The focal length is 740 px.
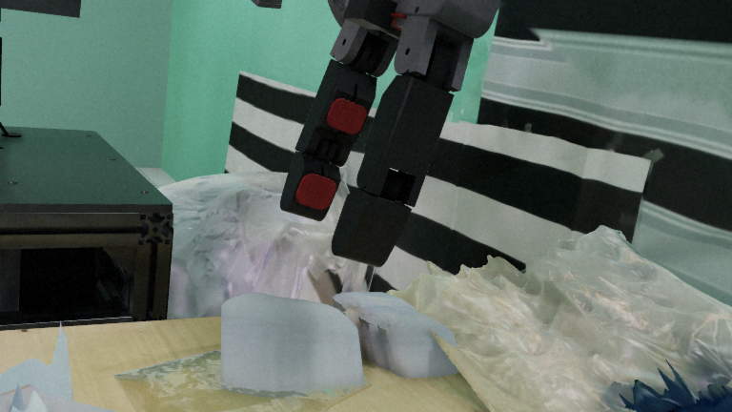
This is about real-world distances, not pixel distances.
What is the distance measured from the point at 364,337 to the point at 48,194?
407 mm

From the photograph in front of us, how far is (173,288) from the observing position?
138.7 cm

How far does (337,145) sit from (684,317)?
0.352m

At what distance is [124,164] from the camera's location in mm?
1044

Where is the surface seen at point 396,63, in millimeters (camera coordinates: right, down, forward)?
(23, -106, 554)

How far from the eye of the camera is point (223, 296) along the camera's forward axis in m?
1.407

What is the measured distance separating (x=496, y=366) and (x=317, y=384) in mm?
169

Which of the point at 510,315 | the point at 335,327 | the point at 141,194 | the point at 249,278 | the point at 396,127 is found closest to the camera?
the point at 396,127

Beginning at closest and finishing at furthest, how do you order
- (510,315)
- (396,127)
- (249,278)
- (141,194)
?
1. (396,127)
2. (510,315)
3. (141,194)
4. (249,278)

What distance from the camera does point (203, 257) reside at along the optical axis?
1418 millimetres

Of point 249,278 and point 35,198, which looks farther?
point 249,278

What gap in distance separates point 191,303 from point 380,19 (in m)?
0.934

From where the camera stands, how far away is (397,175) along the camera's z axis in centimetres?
55.4

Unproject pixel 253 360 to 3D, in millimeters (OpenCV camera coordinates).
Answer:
(-90, 124, 595)

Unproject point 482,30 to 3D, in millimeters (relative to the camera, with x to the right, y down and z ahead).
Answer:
(85, -127, 539)

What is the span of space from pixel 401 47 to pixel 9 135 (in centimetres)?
80.9

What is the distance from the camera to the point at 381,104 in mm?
557

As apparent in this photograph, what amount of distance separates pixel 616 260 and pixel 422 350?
24.3 centimetres

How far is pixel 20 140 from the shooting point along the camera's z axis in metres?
1.115

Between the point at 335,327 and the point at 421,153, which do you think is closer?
the point at 421,153

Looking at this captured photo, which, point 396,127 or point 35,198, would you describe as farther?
point 35,198

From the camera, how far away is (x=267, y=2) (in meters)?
1.010

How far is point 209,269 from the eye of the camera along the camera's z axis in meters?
1.412
